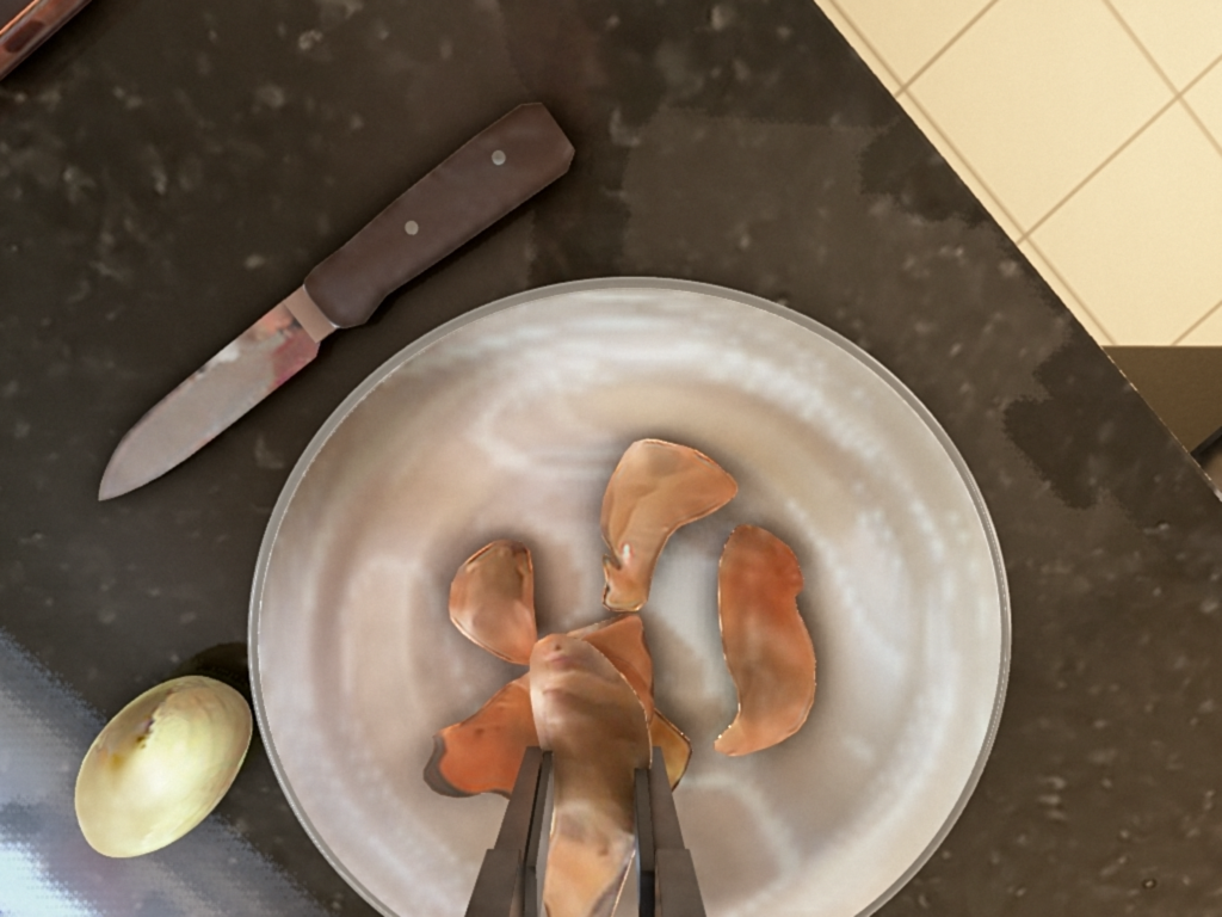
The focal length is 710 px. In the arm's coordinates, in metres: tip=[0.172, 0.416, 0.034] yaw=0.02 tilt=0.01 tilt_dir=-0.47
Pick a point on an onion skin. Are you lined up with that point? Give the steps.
Onion skin: pixel (639, 519)
Where the gripper would land: (595, 697)
Offset right in the picture ≈ 0.013 m
Offset up in the picture ≈ 0.057 m
Picture right, in the arm's axes = (cos(yaw), sin(yaw)) = (cos(0.02), sin(0.02)) = (1.000, 0.020)
Picture up, in the arm's axes = (-sin(yaw), cos(yaw)) = (-0.020, 1.000)
Move = offset right × picture right + offset up × picture up = 0.013 × (1.000, 0.020) + 0.057 × (-0.020, 1.000) = (0.012, 0.057) m
New position = tip + move = (0.172, 0.416) + (0.012, 0.057) = (0.184, 0.473) m
Distance to move = √(0.012² + 0.057²) = 0.058 m
Lined up (within 0.02 m)? 0.058 ≥ 0.02, so no
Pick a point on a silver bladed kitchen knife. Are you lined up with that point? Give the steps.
Silver bladed kitchen knife: pixel (201, 404)
Where the gripper would land: (595, 697)
Offset right in the picture ≈ -0.122 m
Offset up in the picture ≈ 0.089 m
Picture right, in the arm's axes = (cos(yaw), sin(yaw)) = (cos(0.02), sin(0.02)) = (1.000, 0.020)
Picture up, in the arm's axes = (-sin(yaw), cos(yaw)) = (-0.020, 1.000)
Move = offset right × picture right + offset up × picture up = -0.122 × (1.000, 0.020) + 0.089 × (-0.020, 1.000) = (-0.124, 0.087) m
New position = tip + move = (0.172, 0.416) + (-0.124, 0.087) = (0.048, 0.503) m
Distance to move = √((-0.124)² + 0.087²) = 0.151 m
Lined up (within 0.02 m)? 0.151 ≥ 0.02, so no
